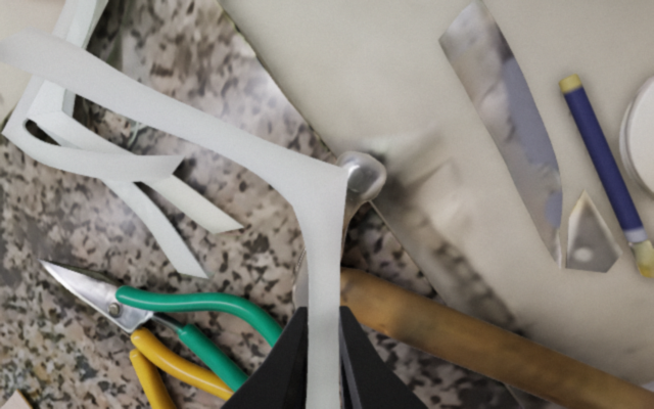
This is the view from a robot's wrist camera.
<question>For the fingers to point straight at the navy pen near (576, 95), how much horizontal and vertical travel is needed? Round it. Say it as you would aloud.</question>
<answer>right: twelve centimetres, up: seven centimetres</answer>
<question>how far do the fingers have to go forward to get to the navy pen near (576, 95)
Round it. Say it as you would aloud.</question>
<answer>seven centimetres</answer>
<question>With depth held fixed, what translation aligns the gripper with the hammer near (431, 329)? Round it. Say it as you would aloud.</question>
<answer>right: five centimetres, down: three centimetres</answer>
<question>Camera view: the scissors near (124, 314) left or right of the gripper?</question>
<answer>left</answer>
<question>Suppose you drive the end effector forward by 1 centimetre. Would you still come up short of the hammer near (431, 329)? True or false?</question>
<answer>true</answer>
